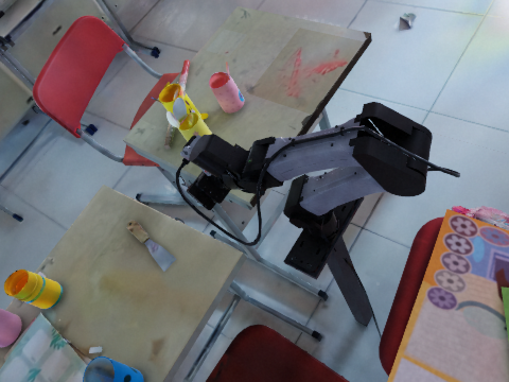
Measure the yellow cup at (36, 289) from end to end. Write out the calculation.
Actual size ~ 12.6 cm
Edges: (7, 278), (60, 299)
Apparent size = sqrt((60 - 7)**2 + (299 - 278)**2) = 57 px
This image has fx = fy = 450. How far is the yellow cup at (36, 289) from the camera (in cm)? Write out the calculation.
Distance = focal length * actual size / apparent size = 450 * 12.6 / 57 = 99.5 cm
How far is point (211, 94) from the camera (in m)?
1.322
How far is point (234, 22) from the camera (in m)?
1.469
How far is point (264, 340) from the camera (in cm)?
120.7
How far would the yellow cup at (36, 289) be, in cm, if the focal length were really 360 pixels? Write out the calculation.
Distance = focal length * actual size / apparent size = 360 * 12.6 / 57 = 79.6 cm
